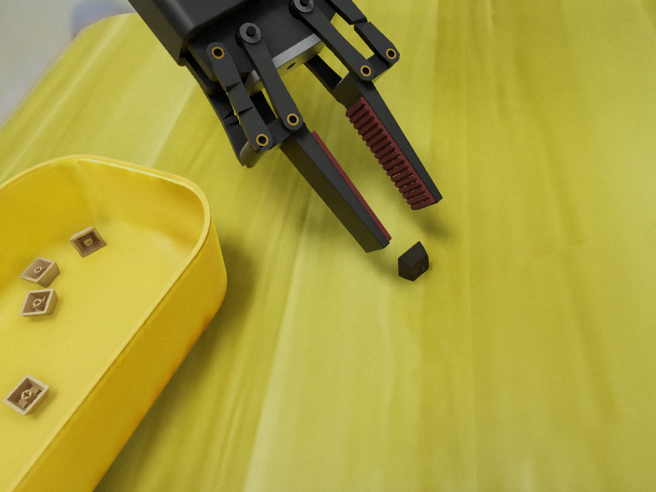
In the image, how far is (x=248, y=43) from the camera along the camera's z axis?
254mm

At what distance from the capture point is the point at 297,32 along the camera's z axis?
0.883 feet

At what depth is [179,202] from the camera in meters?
0.315

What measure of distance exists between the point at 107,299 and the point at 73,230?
0.228ft

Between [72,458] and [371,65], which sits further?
[371,65]

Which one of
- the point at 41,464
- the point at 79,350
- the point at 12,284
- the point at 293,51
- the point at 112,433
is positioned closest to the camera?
the point at 41,464

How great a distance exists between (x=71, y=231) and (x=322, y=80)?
205 millimetres

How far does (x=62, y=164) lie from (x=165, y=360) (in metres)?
0.156

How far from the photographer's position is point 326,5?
0.910 ft

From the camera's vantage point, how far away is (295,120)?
0.260 meters

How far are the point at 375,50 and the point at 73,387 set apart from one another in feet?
0.813

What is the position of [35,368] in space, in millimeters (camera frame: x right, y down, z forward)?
(-169, 71, 302)

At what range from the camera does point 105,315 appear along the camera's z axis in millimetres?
320

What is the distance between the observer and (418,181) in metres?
0.286

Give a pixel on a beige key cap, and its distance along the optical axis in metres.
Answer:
(36,392), 0.287 metres

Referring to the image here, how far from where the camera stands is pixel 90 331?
1.029 feet

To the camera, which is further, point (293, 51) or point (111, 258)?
point (111, 258)

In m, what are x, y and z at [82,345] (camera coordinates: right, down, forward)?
(-0.145, 0.059, 0.308)
